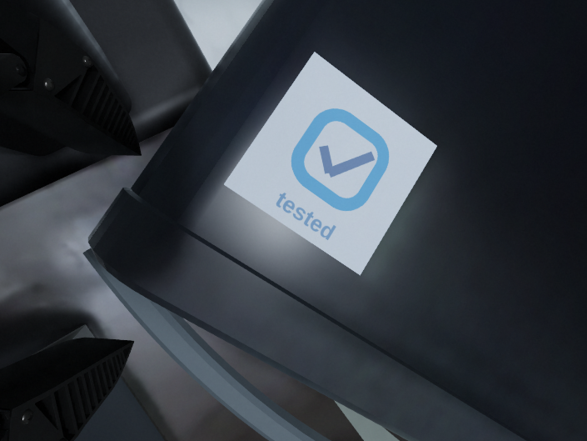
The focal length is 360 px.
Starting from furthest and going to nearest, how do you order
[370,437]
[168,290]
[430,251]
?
[370,437] → [430,251] → [168,290]

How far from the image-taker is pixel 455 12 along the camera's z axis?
0.12 m

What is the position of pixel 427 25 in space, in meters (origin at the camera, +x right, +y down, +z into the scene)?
(0.044, -0.065, 0.119)

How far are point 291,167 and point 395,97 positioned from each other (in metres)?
0.04

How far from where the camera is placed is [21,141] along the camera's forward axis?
0.46 meters

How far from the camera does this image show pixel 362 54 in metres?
0.11

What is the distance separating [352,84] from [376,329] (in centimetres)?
8.0

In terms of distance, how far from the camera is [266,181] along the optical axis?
0.11 m

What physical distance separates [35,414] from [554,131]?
0.645 feet

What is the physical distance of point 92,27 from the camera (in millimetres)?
567

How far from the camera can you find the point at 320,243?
11.3 cm

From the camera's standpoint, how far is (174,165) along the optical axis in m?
0.11

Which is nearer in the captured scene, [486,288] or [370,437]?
[486,288]

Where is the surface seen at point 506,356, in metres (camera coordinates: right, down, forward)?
(0.080, 0.051, 0.135)

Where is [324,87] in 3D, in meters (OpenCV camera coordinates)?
(0.010, -0.041, 0.111)

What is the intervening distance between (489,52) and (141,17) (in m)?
0.62

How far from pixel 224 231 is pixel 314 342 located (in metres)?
0.04

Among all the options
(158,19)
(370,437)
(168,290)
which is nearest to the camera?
(168,290)

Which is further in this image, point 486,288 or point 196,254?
point 486,288

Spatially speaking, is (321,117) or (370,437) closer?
(321,117)

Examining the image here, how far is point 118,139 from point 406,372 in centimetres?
14.0

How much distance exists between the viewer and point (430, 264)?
0.407 ft

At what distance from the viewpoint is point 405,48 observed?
0.12 meters
